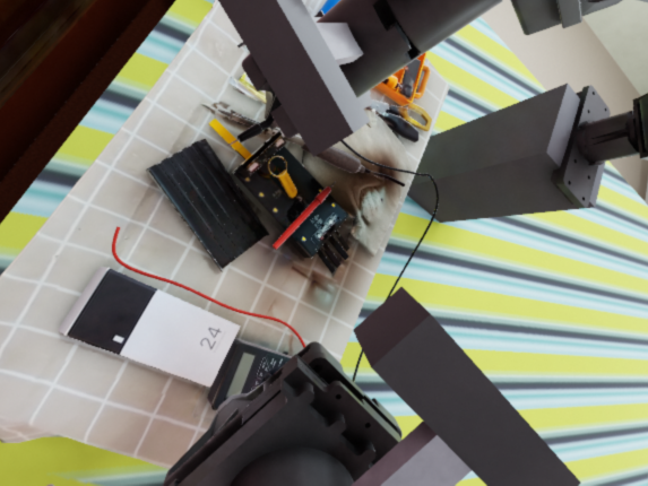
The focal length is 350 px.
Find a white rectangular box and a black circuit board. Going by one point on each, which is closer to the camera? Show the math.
White rectangular box: at (182, 352), depth ≈ 32.3 cm
Black circuit board: at (279, 189), depth ≈ 39.2 cm
Depths: 32.3 < 39.2
Closer to the camera: white rectangular box
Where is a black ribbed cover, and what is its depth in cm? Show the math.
Position in the image: (234, 230)
Opposite edges: (174, 153), (246, 250)
Size in pixels = √((246 - 174)² + (250 - 153)²) = 121 px
Real size ≈ 12.4 cm
Depth = focal length · real size / size in pixels = 350 · 12.4 / 121 = 35.9 cm
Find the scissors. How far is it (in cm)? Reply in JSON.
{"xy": [397, 118], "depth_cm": 49.1}
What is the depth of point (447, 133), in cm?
74.6
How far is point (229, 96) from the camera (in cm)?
39.5
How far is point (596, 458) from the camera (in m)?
1.024
